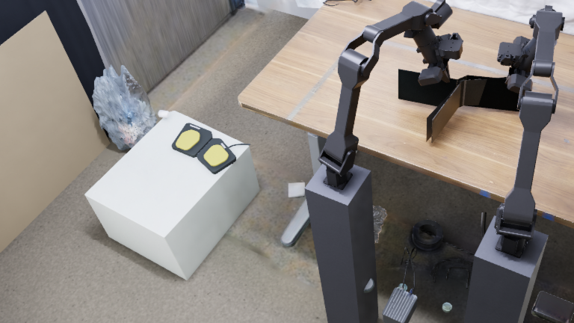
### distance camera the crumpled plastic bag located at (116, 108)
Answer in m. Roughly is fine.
3.0 m

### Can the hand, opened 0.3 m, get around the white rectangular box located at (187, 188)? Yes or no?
no

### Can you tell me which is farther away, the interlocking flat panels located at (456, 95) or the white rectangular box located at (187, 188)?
the white rectangular box

